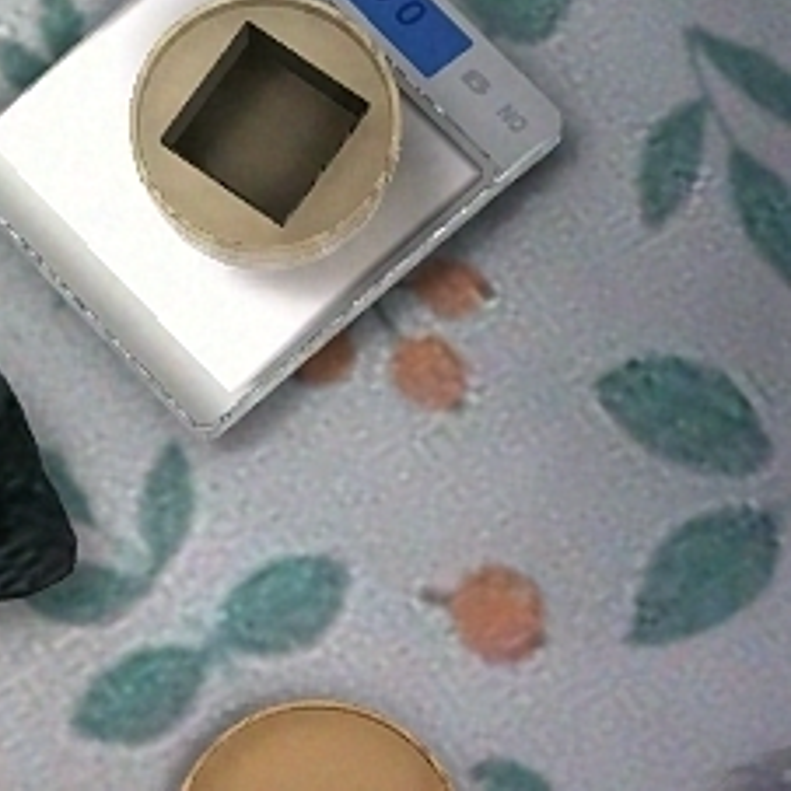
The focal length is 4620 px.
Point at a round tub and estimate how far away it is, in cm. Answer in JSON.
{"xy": [253, 113], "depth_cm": 118.0}
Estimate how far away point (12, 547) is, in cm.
116.0
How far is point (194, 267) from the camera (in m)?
1.177
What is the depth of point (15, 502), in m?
1.165
